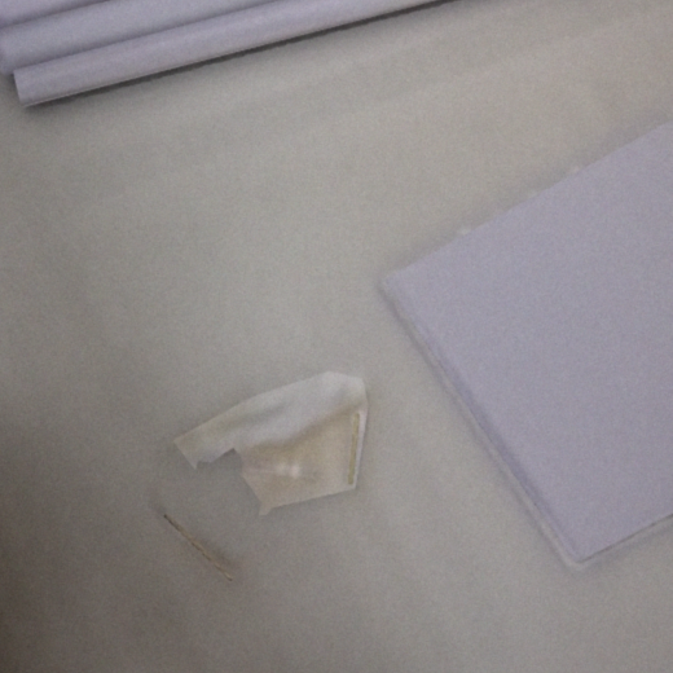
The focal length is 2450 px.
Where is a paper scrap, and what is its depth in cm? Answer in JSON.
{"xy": [282, 405], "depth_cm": 66.8}
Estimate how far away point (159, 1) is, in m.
0.709
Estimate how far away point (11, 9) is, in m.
0.707
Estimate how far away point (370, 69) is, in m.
0.715
